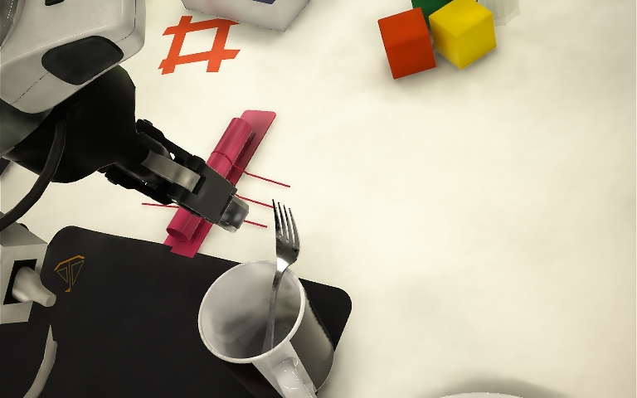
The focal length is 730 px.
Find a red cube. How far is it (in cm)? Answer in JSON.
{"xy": [417, 46], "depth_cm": 78.0}
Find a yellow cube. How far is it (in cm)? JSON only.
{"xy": [456, 21], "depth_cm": 76.8}
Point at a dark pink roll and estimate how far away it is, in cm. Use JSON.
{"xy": [239, 144], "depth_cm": 79.6}
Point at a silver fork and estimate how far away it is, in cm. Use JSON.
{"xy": [283, 252], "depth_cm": 57.3}
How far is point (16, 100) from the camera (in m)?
0.32
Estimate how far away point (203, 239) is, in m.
0.75
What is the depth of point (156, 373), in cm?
67.4
